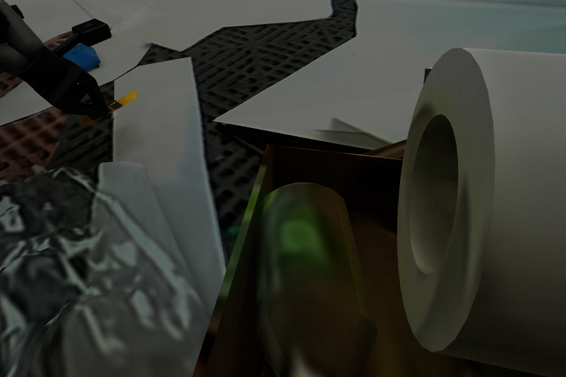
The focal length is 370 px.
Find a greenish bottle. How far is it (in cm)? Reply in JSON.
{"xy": [313, 310], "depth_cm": 19.5}
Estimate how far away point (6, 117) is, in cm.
76.0
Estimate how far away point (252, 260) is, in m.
0.270
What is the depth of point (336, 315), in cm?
19.4
